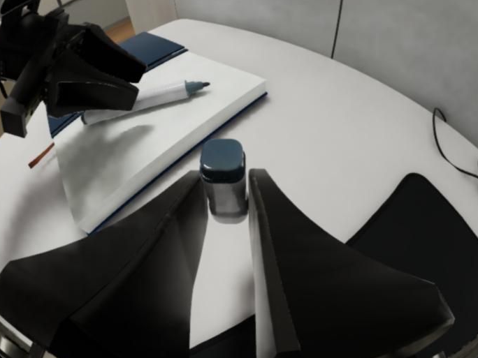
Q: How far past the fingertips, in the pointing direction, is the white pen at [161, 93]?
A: Roughly 11.5 centimetres.
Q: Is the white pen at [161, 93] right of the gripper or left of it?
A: From what I can see, left.
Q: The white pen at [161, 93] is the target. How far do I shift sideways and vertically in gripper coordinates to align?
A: Shift 7.0 centimetres to the left and 2.4 centimetres up.
